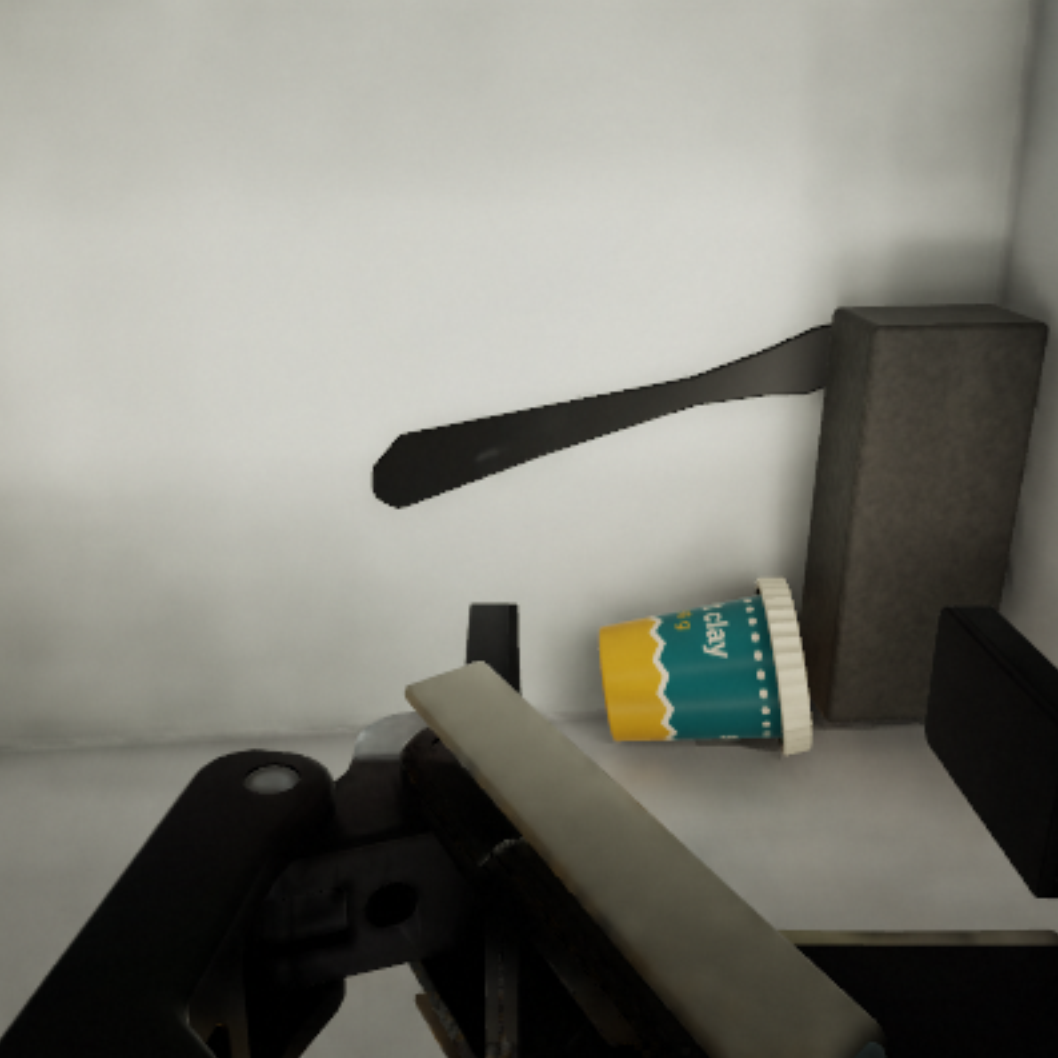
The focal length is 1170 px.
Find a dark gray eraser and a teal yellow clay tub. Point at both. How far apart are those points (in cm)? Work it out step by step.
Dark gray eraser: pixel (952, 422), depth ~ 32.0 cm
Teal yellow clay tub: pixel (643, 670), depth ~ 33.9 cm
Gap in the image plane ~ 10.8 cm
Depth gap = 33.9 - 32.0 = 1.9 cm
Distance = sqrt(gap in the image plane**2 + depth gap**2) = sqrt(10.8**2 + 1.9**2) = 11.0 cm
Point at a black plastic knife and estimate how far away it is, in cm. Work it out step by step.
Pixel: (443, 462)
Opposite edges: (370, 480), (828, 350)
Apparent size = sqrt((828 - 370)**2 + (480 - 350)**2) = 476 px
Physical size ~ 14.0 cm
Distance = focal length * physical size / apparent size = 1170 * 14.0 / 476 = 34.4 cm
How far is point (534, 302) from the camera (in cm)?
33.3
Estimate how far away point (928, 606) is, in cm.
34.0
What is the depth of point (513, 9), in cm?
30.7
